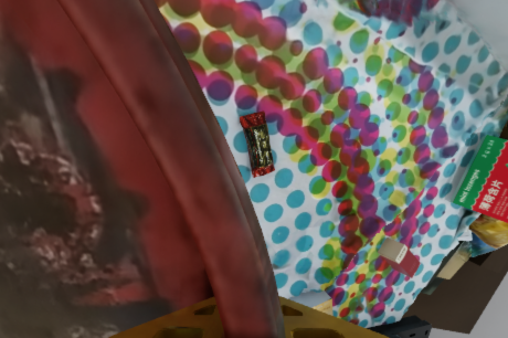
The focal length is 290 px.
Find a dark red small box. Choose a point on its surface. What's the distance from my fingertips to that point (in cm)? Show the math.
Where the fingertips would meet: pixel (246, 310), depth ≈ 8.9 cm
Dark red small box: pixel (399, 255), depth ≈ 40.7 cm
Forward = object depth − fingertip depth = 40.7 − 8.9 = 31.8 cm
Right of the fingertips ≈ 22.5 cm
Down from the fingertips ≈ 7.5 cm
Straight-line distance = √(forward² + right² + down²) = √(31.8² + 22.5² + 7.5²) = 39.7 cm
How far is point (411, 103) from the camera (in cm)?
37.6
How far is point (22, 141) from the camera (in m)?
0.088
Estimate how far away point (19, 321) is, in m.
0.113
